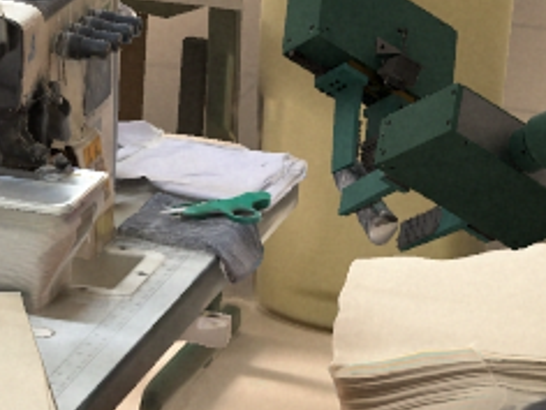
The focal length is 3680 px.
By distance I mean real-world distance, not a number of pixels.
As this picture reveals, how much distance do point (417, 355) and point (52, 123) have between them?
1.755 ft

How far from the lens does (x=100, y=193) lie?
313.0cm

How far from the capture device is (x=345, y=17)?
9.789 feet

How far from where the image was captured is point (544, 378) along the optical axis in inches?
137.82

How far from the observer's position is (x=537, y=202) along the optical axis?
280.4cm

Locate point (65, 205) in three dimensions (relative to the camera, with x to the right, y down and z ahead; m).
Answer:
(-0.171, 0.000, 3.042)

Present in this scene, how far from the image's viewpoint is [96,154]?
3223mm

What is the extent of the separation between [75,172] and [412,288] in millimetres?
651

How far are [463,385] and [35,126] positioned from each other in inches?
23.08

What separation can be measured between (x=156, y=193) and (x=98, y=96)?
14.2 centimetres

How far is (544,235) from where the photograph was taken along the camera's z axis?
2.843 m

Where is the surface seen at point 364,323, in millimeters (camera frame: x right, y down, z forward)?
(89, 115, 3598)

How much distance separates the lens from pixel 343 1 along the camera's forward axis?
2.989 meters

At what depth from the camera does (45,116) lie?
3.143m

